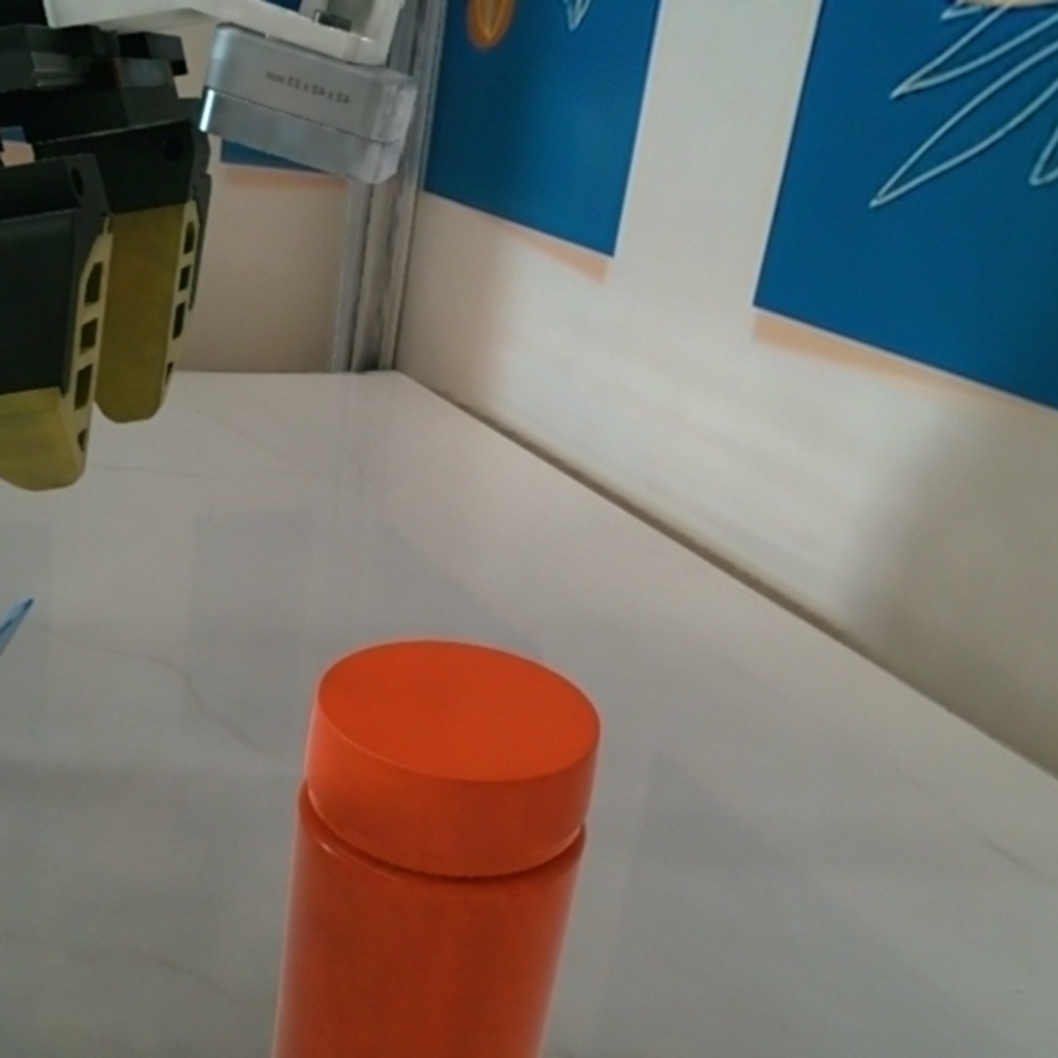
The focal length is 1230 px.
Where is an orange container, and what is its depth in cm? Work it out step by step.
Position in the image: (455, 718)
Edge pixels: (309, 738), (594, 779)
Apparent size = sqrt((594 - 309)^2 + (779 - 738)^2) = 288 px
Real size: about 4.9 cm
Distance from the camera = focal length * real size / apparent size = 1230 * 4.9 / 288 = 20.9 cm
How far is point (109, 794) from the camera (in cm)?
37.1
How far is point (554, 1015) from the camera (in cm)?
31.0
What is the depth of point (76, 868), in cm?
33.6
